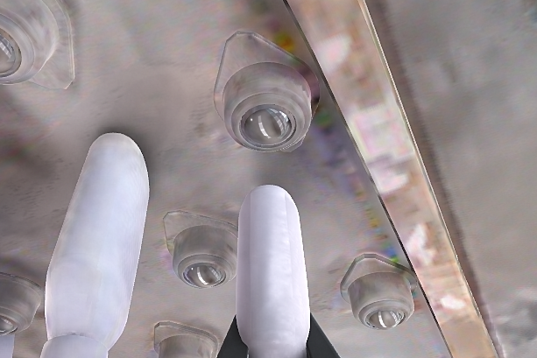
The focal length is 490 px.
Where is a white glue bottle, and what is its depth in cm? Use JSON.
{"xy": [274, 353], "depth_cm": 10.9}
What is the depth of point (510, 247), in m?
0.193
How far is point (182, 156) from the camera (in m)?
0.163
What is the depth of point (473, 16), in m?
0.131
